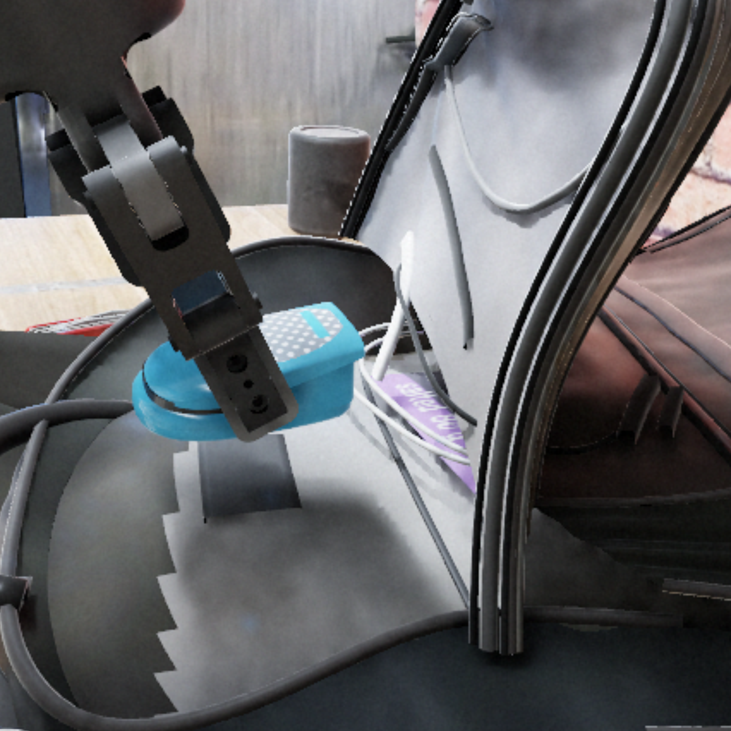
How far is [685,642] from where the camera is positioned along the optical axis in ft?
0.877

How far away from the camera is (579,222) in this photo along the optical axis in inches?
9.14

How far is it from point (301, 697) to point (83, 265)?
659 mm

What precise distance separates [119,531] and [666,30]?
0.834 ft

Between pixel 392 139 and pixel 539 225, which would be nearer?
pixel 539 225

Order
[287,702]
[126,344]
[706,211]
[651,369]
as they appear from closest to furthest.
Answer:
[287,702] < [651,369] < [126,344] < [706,211]

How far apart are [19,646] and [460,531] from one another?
0.155m

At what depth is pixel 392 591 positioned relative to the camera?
1.051ft

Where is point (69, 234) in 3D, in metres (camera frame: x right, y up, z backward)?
(-0.289, 0.129, -0.931)

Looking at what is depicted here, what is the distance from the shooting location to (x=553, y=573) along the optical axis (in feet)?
1.098

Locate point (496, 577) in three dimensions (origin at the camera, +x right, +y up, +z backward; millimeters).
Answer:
(37, -60, -264)

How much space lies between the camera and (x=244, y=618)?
1.011 ft

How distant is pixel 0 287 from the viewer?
78.1 centimetres

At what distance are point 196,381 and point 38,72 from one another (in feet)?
0.353

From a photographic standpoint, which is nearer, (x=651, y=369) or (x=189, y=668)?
(x=189, y=668)

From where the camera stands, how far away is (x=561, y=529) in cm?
35.7

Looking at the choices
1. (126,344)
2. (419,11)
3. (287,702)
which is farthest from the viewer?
(419,11)

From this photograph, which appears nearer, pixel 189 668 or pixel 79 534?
pixel 189 668

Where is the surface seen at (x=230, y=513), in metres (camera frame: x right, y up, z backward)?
(-0.049, -0.055, -0.349)

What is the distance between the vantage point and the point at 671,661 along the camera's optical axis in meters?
0.266

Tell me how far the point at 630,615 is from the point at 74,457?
9.75 inches

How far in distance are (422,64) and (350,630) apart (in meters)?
0.278

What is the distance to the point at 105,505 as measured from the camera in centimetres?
36.9
